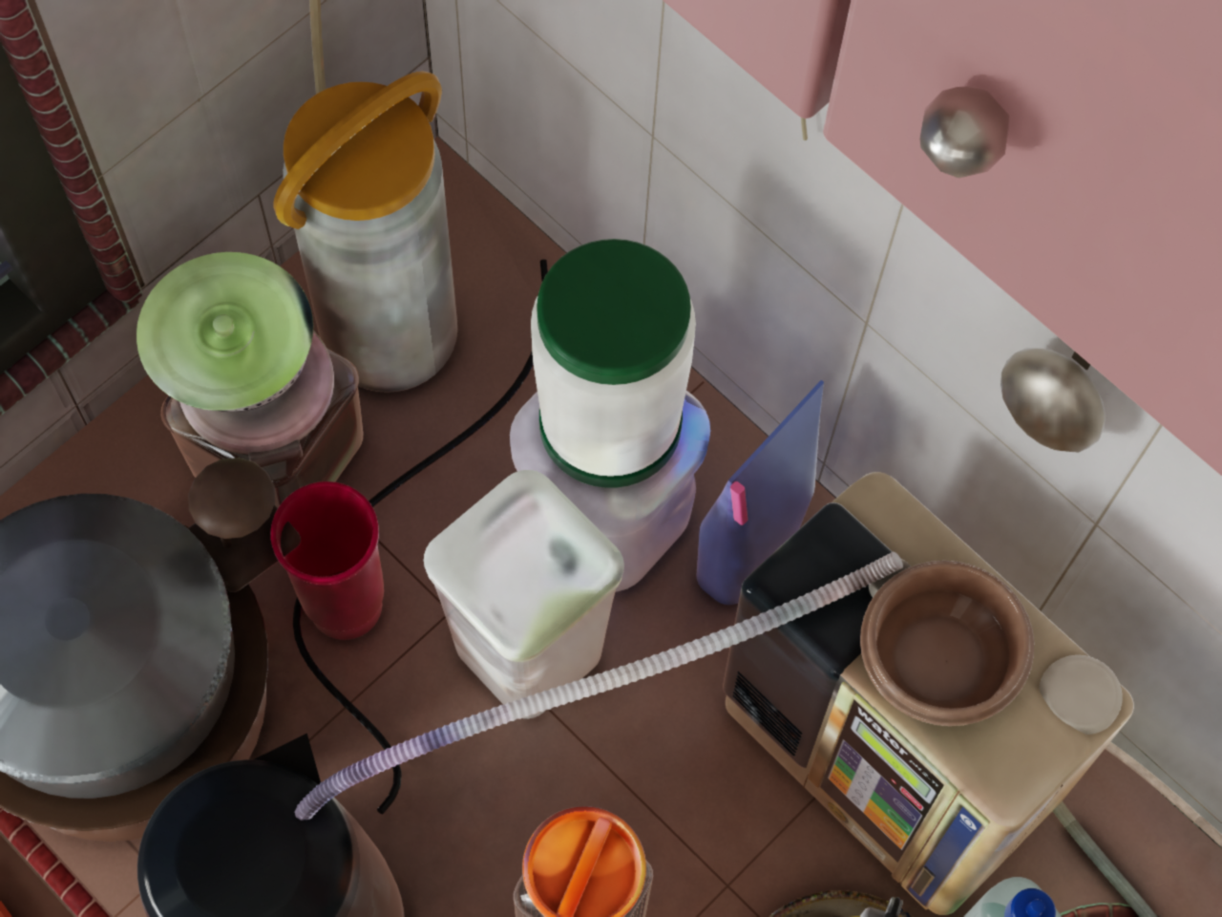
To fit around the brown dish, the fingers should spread 10 centimetres.
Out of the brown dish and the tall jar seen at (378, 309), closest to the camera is the brown dish.
